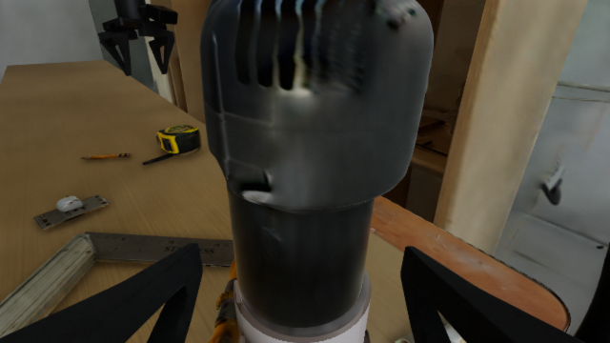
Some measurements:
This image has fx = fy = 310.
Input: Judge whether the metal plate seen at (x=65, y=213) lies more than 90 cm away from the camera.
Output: No.
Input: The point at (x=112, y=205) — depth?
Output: About 41.0 cm.
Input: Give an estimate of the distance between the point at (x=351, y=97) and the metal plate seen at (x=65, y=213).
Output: About 43.7 cm.
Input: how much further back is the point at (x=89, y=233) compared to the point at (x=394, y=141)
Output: About 25.2 cm.
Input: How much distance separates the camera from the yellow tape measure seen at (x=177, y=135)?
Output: About 53.2 cm.
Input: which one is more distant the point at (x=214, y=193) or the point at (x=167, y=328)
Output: The point at (x=214, y=193).
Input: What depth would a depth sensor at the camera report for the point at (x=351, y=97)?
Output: About 7.9 cm.
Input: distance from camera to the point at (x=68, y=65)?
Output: About 143.9 cm.
